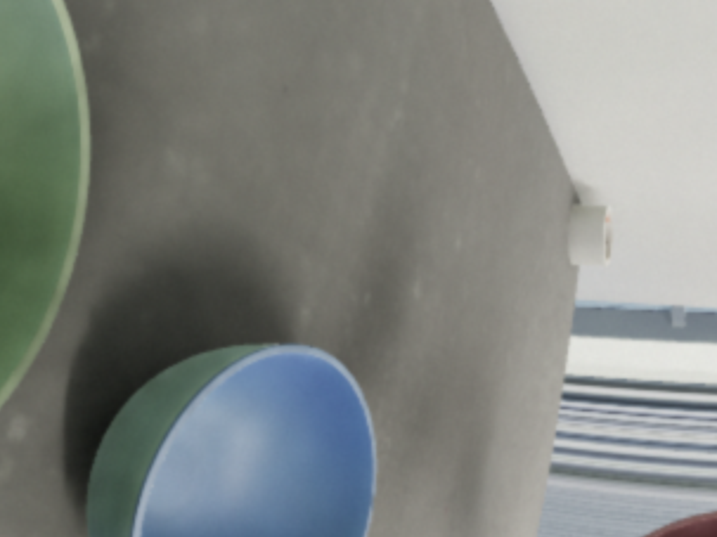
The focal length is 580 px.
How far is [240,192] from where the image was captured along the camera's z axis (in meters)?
0.290

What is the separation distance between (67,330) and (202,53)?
0.141 metres

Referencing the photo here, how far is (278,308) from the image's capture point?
32.1 centimetres

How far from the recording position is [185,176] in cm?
25.9

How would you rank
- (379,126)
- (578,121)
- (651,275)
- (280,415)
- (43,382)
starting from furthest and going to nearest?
1. (651,275)
2. (578,121)
3. (379,126)
4. (280,415)
5. (43,382)

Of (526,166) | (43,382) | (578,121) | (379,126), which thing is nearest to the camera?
(43,382)

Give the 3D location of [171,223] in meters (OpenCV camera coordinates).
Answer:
(-0.085, -0.020, 0.255)

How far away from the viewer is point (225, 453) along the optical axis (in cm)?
28.0

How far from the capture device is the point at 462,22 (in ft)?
1.666

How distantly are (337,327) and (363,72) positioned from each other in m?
0.171

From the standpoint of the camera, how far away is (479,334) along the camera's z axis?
0.583m

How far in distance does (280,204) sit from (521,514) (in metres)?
0.675

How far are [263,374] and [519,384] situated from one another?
527 mm

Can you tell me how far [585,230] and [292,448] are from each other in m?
0.742

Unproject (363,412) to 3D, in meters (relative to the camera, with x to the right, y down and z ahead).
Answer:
(0.001, 0.067, 0.266)

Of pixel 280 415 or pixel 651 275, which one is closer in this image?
pixel 280 415

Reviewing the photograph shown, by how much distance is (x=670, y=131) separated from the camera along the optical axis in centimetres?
70.2

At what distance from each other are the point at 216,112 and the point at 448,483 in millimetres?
422

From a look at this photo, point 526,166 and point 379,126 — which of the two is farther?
point 526,166

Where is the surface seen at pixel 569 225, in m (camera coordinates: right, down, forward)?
(0.346, -0.070, 0.907)

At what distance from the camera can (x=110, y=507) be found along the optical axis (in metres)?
0.168

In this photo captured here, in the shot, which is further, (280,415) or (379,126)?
(379,126)

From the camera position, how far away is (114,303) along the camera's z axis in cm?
23.1
